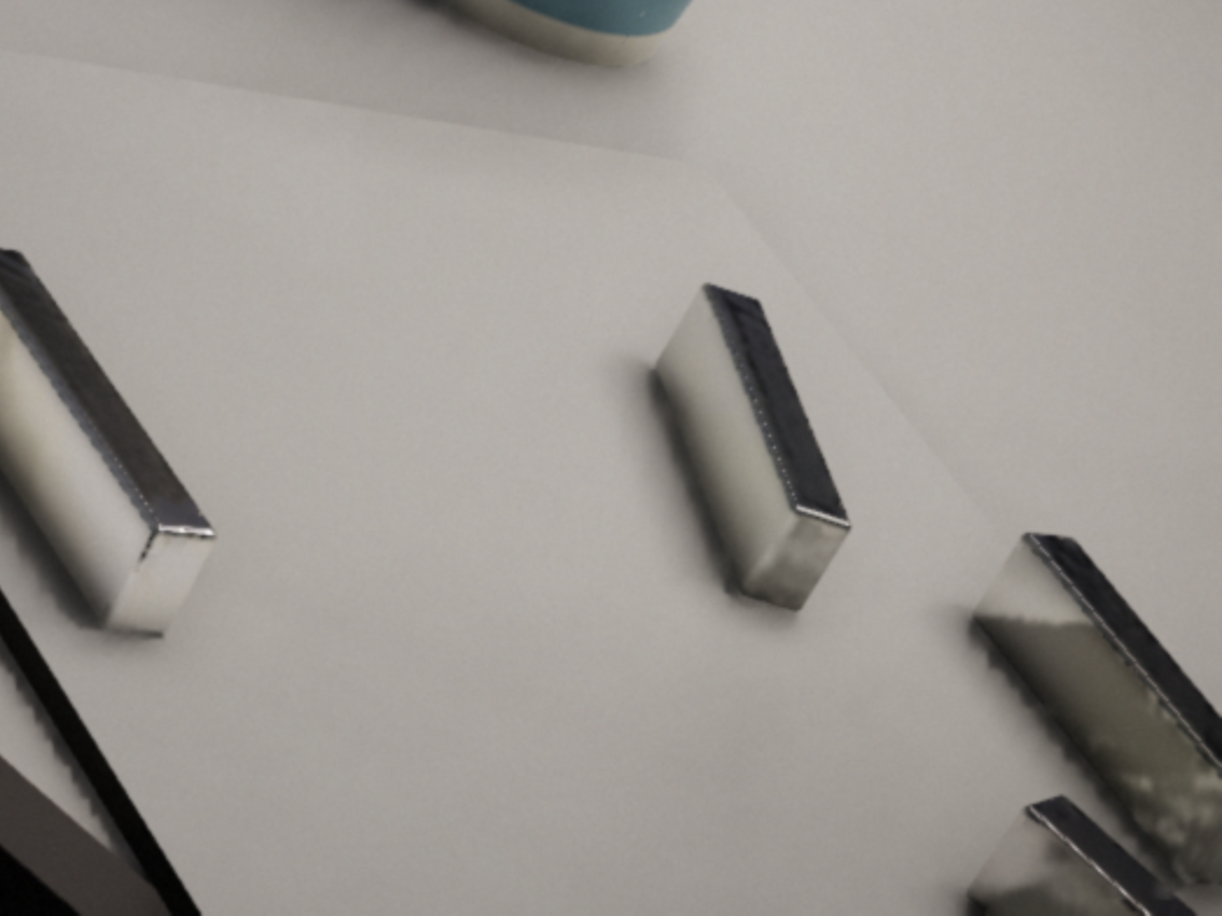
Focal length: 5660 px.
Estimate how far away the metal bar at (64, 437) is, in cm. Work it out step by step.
True size ≈ 1.9 cm
Edges: (6, 476), (123, 398)
Size in the image = √((123 - 6)² + (476 - 398)²) = 141 px
Depth = focal length × true size / size in the image = 5660 × 1.9 / 141 = 76.3 cm
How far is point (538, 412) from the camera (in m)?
0.832
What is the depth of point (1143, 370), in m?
0.959
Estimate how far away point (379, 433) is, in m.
0.804
